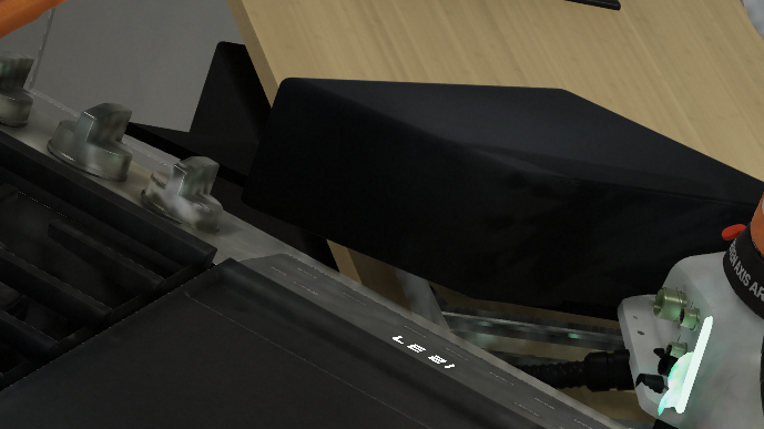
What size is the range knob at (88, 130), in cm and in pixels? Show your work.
Real span ≈ 4.5 cm
Edges: (63, 120), (129, 148)
Apparent span = sqrt((129 - 63)^2 + (148 - 120)^2) = 72 px
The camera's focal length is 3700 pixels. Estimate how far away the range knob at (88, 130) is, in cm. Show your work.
Depth = focal length * real span / apparent span = 3700 * 4.5 / 72 = 231.2 cm
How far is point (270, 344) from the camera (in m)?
2.15
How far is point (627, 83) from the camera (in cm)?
318.2
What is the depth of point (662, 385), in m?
2.60
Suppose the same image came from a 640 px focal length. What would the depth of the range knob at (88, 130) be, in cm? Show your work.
Depth = focal length * real span / apparent span = 640 * 4.5 / 72 = 40.0 cm
